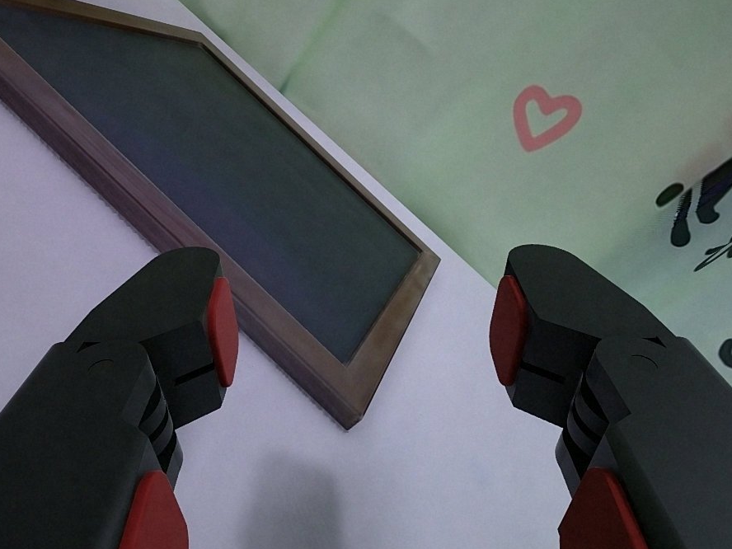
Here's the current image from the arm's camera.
The range from the camera to point (14, 213) is 0.20 meters.
From where the picture was taken, the brown framed black chalkboard at pixel (117, 69) is about 0.33 meters away.
Between point (256, 520) and point (412, 290), the one that comes first in depth is point (256, 520).
The depth of point (329, 522) is 0.20 meters.
